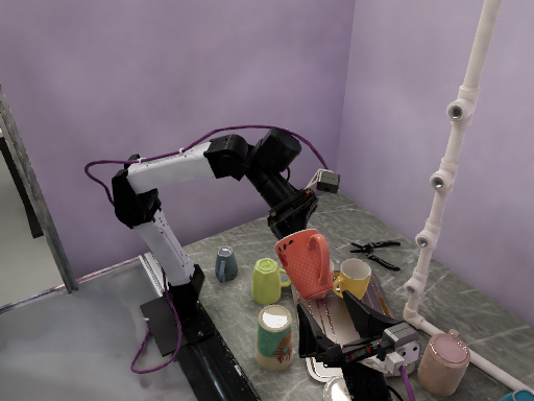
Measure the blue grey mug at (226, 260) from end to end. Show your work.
Real size ≈ 10.4 cm
Edge pixels: (226, 246), (226, 281)
Apparent size = 281 − 246 = 35 px
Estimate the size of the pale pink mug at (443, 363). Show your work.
Real size ≈ 14.9 cm
Edge pixels: (431, 392), (457, 331)
Apparent size = √((457 − 431)² + (392 − 331)²) = 66 px
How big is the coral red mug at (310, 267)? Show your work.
Real size ≈ 11.1 cm
Edge pixels: (294, 233), (324, 294)
Apparent size = √((324 − 294)² + (294 − 233)²) = 68 px
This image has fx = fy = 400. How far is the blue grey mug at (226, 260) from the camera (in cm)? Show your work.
Depth = focal length × real size / apparent size = 400 × 10.4 / 35 = 118.9 cm
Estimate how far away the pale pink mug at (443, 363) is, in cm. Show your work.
Depth = focal length × real size / apparent size = 400 × 14.9 / 66 = 90.3 cm
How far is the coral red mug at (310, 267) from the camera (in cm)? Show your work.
Depth = focal length × real size / apparent size = 400 × 11.1 / 68 = 65.3 cm
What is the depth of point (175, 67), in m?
1.08
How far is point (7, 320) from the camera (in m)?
1.06
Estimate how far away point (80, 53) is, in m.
0.95
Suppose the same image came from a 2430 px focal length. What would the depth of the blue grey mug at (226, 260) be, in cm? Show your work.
Depth = focal length × real size / apparent size = 2430 × 10.4 / 35 = 722.1 cm
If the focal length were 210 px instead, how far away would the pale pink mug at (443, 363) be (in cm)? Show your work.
Depth = focal length × real size / apparent size = 210 × 14.9 / 66 = 47.4 cm
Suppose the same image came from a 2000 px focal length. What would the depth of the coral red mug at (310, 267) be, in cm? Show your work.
Depth = focal length × real size / apparent size = 2000 × 11.1 / 68 = 326.5 cm
